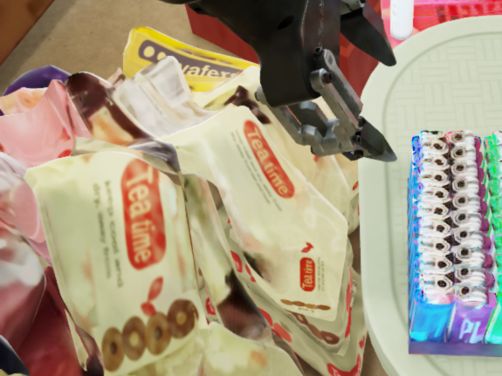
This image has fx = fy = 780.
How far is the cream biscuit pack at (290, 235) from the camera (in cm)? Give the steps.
Real size ≈ 22.6 cm
Edges: (210, 117), (337, 303)
Size in the image = sqrt((337 - 210)^2 + (303 - 117)^2) = 225 px
Distance = focal length * real size / size in the image = 780 * 22.6 / 225 = 78.3 cm
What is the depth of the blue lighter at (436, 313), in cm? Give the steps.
Real size ≈ 2.3 cm
Edges: (413, 310), (450, 315)
Size in the image = sqrt((450 - 413)^2 + (315 - 310)^2) = 37 px
Distance = focal length * real size / size in the image = 780 * 2.3 / 37 = 48.5 cm
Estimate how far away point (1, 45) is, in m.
1.311
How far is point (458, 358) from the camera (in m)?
0.515
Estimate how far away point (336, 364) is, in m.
0.927
